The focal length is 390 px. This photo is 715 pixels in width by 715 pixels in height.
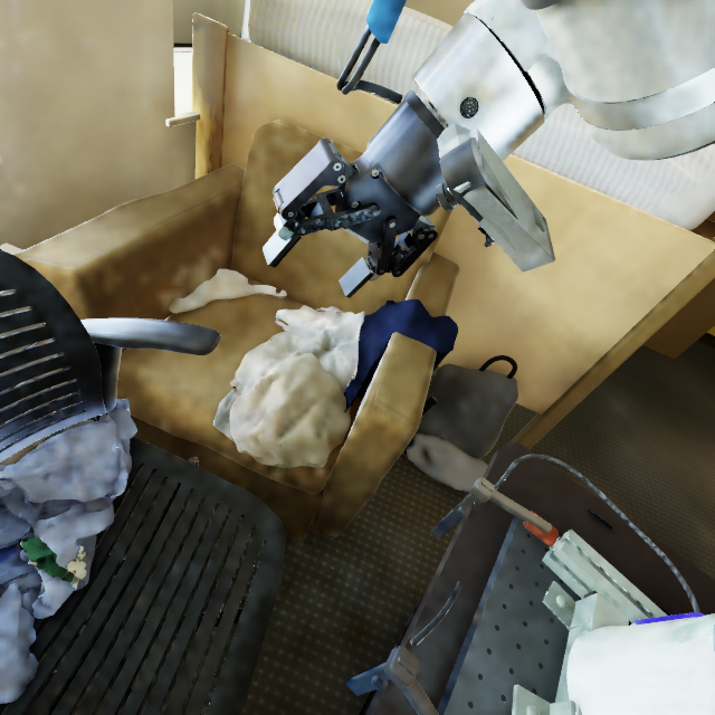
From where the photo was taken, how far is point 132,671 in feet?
1.761

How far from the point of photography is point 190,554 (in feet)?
2.139

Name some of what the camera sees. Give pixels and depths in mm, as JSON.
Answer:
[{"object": "black chair", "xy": [107, 592], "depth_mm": 599}, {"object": "white shirt", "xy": [332, 340], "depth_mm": 956}, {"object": "white cloth", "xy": [234, 280], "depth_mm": 1154}, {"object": "dark blue cloth", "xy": [397, 314], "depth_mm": 939}, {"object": "crumpled clothes", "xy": [307, 419], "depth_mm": 797}]

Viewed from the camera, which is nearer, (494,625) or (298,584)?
(494,625)

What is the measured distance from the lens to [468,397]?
1.430 meters

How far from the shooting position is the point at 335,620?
105.3cm

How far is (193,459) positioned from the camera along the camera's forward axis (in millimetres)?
749

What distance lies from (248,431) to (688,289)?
3.998ft

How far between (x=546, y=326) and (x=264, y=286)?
36.52 inches

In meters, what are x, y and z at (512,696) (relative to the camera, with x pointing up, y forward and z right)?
(-0.320, 0.372, 0.146)

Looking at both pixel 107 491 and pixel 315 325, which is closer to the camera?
pixel 107 491

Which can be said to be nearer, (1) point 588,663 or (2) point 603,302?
(1) point 588,663

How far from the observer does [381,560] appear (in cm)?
119.9

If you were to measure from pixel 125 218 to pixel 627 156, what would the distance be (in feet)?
3.067

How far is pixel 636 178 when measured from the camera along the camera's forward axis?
1047 mm

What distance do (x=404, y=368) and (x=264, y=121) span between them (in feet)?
3.028

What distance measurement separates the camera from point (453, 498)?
142.6cm

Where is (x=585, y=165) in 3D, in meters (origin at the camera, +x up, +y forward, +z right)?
(0.515, 1.060, 0.614)
